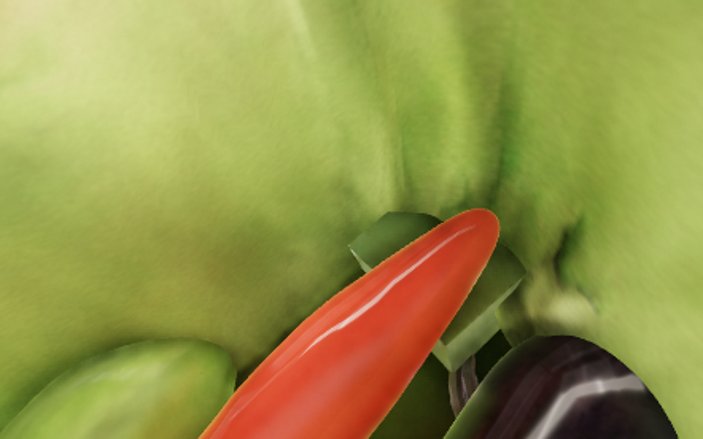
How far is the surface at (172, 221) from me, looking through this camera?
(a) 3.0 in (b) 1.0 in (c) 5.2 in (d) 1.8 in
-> (a) 3.0 in
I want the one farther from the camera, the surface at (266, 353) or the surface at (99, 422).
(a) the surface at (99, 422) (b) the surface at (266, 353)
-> (b) the surface at (266, 353)
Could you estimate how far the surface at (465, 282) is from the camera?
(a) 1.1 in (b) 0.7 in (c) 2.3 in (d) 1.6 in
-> (c) 2.3 in
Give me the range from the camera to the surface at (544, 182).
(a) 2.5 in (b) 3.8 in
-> (a) 2.5 in
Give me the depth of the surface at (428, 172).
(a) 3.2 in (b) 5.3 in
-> (a) 3.2 in
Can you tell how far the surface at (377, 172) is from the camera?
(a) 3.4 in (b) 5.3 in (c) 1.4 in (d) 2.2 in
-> (a) 3.4 in
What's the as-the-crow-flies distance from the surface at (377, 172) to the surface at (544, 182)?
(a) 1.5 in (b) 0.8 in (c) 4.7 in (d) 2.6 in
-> (a) 1.5 in
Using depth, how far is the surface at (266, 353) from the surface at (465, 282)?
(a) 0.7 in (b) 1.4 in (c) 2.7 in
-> (c) 2.7 in
